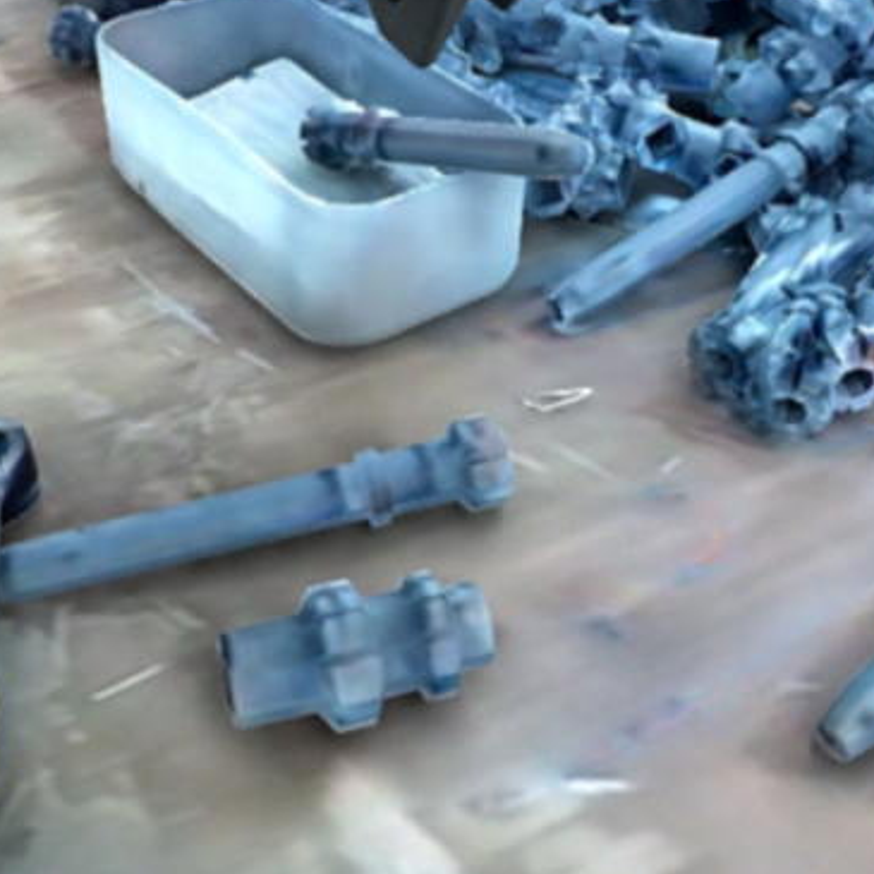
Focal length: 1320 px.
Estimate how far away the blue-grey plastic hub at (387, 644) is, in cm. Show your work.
Actual size: about 4.3 cm
Edge pixels: (223, 682), (490, 622)
Size in the image = sqrt((490 - 223)^2 + (682 - 622)^2) = 274 px
Depth = focal length * actual size / size in the image = 1320 * 4.3 / 274 = 20.7 cm
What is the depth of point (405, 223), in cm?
27.8
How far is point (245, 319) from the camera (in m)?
0.306
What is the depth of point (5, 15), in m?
0.449
